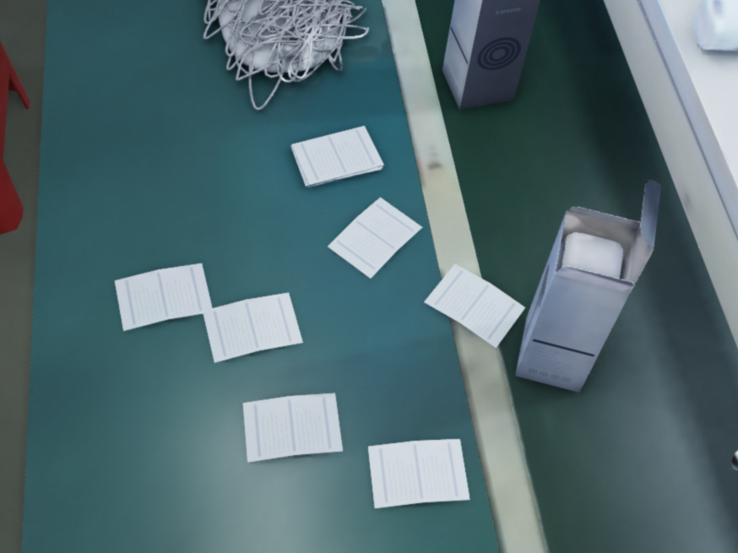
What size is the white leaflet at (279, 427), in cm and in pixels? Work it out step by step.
Real span ≈ 8.4 cm
Opposite edges: (244, 432), (338, 421)
Span in pixels = √((338 − 244)² + (432 − 421)²) = 95 px
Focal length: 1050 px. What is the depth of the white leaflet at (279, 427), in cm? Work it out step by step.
Depth = focal length × real span / span in pixels = 1050 × 8.4 / 95 = 92.8 cm
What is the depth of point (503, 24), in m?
1.108
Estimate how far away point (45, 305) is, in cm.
99.8
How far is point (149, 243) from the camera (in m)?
1.051
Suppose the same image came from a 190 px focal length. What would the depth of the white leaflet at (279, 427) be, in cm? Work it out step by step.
Depth = focal length × real span / span in pixels = 190 × 8.4 / 95 = 16.8 cm
